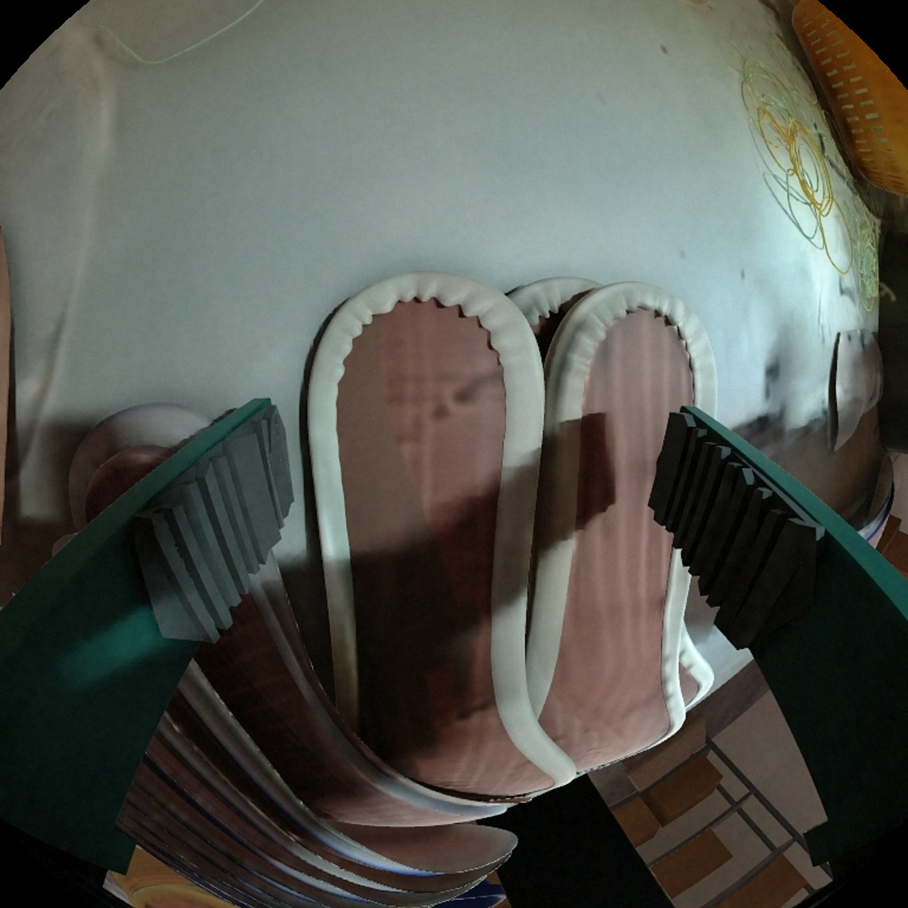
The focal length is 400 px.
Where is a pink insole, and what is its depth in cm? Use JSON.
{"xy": [430, 425], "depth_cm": 9.0}
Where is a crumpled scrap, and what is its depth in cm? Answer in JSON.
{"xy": [862, 355], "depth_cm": 15.4}
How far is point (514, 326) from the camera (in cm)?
8.8
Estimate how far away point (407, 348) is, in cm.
8.7
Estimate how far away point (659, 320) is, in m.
0.09
